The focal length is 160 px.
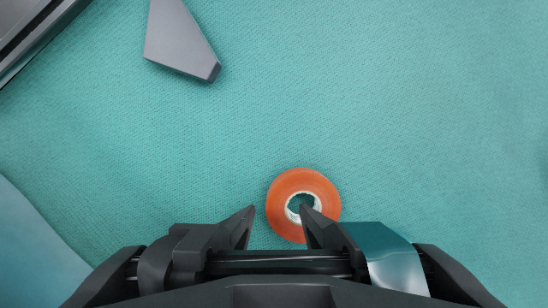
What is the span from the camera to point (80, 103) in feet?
0.533

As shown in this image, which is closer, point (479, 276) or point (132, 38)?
point (132, 38)

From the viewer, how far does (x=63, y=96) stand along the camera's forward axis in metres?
0.161

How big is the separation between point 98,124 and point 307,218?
228 mm

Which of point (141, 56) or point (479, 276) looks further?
point (479, 276)

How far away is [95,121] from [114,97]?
0.032 metres

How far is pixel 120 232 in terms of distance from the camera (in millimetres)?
179

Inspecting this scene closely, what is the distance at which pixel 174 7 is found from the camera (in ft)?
0.455

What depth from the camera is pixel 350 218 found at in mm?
178

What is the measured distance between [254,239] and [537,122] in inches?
12.64

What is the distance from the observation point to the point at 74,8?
13.8cm

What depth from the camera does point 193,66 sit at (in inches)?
5.70

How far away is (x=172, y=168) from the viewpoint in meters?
0.171

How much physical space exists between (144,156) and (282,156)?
0.482 ft

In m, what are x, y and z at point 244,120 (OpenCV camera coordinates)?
(-0.031, -0.035, 0.164)

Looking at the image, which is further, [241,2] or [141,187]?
[141,187]

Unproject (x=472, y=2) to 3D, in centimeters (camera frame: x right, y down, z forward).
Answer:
(18.6, -14.2, 14.9)
